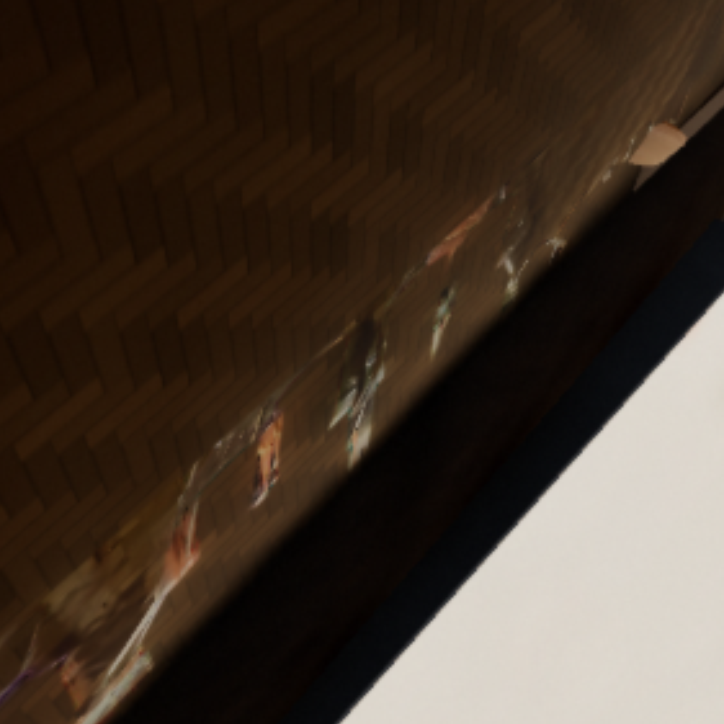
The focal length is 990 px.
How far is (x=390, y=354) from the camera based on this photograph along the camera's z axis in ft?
3.683

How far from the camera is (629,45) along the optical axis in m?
1.174

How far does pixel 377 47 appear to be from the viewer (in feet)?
2.352

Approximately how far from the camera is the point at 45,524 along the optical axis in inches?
28.68

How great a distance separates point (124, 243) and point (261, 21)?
15.8 centimetres

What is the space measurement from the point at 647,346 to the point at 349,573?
3.462 feet

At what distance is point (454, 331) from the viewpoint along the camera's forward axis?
127.0 centimetres

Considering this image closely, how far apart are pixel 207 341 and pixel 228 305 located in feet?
0.108

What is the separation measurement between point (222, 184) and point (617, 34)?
2.120 ft

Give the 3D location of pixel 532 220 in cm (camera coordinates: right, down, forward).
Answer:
(21.7, -18.1, 126.3)

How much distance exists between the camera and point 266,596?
4.188 ft

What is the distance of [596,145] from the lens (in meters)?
1.302

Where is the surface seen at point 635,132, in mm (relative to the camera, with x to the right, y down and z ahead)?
(392, -329, 1419)

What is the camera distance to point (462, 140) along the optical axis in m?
0.938

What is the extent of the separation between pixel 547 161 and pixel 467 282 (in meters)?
0.171

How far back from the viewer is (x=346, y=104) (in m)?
0.728

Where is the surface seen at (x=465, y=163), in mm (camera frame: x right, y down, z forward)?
(102, -196, 976)
